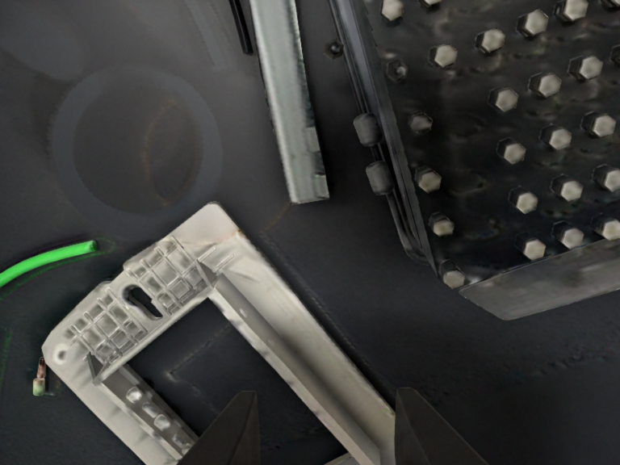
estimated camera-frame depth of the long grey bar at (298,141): 6 inches
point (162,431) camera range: 7 inches
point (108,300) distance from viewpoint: 7 inches
